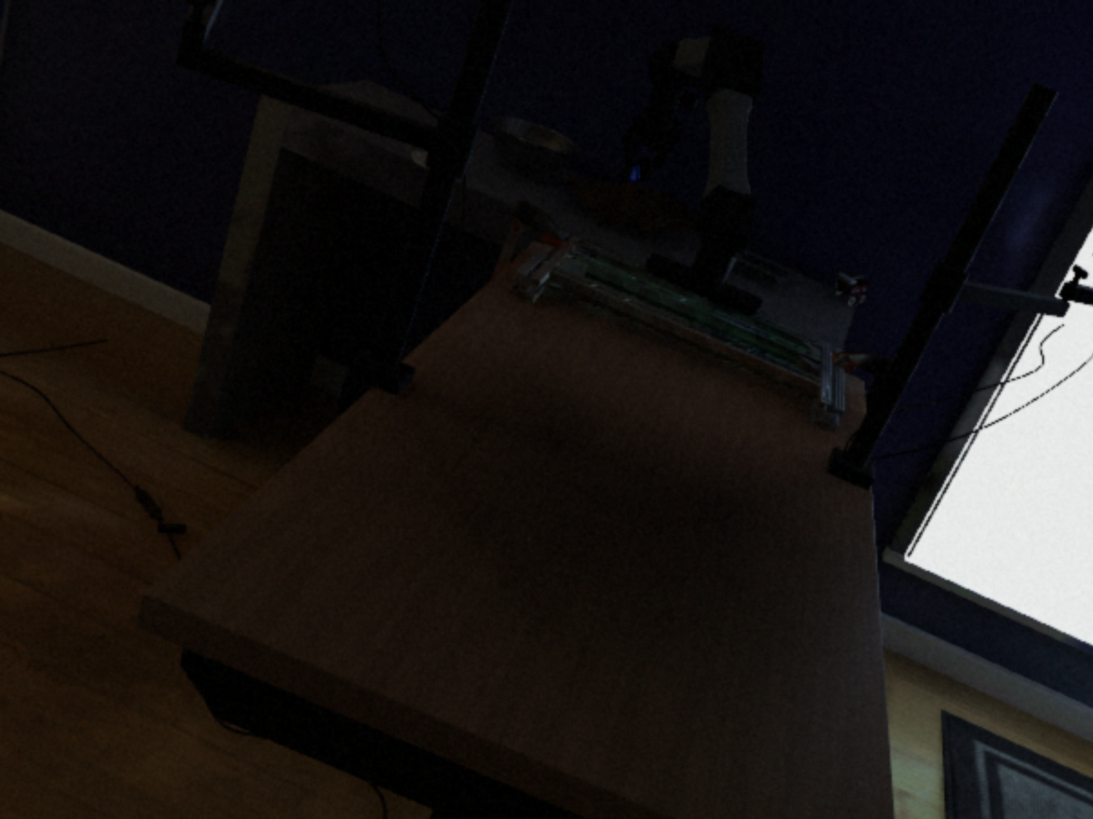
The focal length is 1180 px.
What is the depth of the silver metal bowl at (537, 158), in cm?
236.0
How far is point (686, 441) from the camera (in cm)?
147.8
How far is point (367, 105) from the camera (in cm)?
117.9
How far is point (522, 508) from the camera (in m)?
1.178
